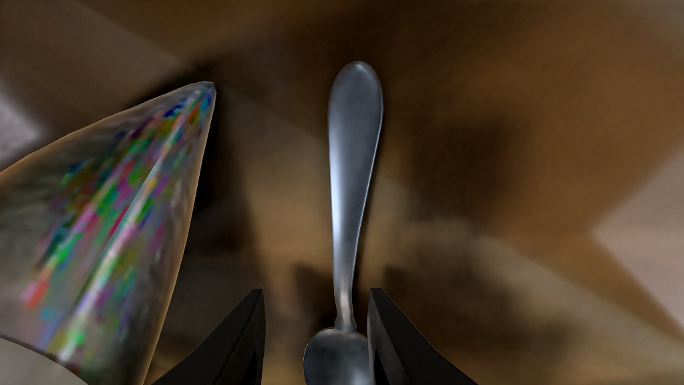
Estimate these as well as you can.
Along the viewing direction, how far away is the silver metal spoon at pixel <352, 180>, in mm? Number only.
103
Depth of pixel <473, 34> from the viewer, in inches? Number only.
3.6
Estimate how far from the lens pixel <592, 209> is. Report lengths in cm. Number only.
11.3
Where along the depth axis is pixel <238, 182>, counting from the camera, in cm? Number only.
11.7
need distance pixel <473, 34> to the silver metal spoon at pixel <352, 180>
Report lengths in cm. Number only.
4.3
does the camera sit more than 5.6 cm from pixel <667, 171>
Yep
